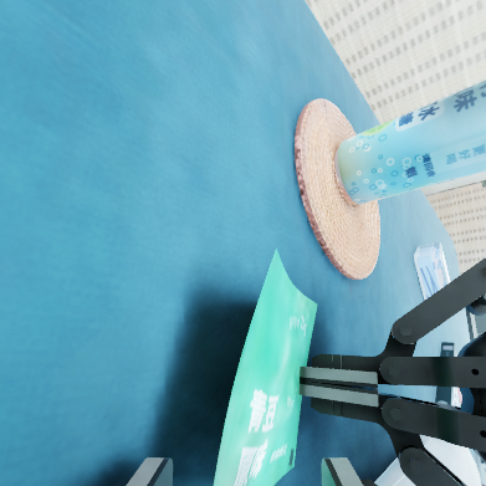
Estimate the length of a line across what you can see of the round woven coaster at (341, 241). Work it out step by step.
Actual size ≈ 14.8 cm
Opposite edges: (308, 103), (364, 278)
Size in the image = √((364 - 308)² + (278 - 103)²) = 184 px
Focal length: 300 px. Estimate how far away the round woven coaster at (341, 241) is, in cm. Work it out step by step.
Depth = focal length × actual size / size in the image = 300 × 14.8 / 184 = 24.1 cm
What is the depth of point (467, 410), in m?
0.128
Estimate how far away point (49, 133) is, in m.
0.091
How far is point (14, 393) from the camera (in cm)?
7.6
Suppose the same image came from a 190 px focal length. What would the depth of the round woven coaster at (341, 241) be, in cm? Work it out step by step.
Depth = focal length × actual size / size in the image = 190 × 14.8 / 184 = 15.3 cm
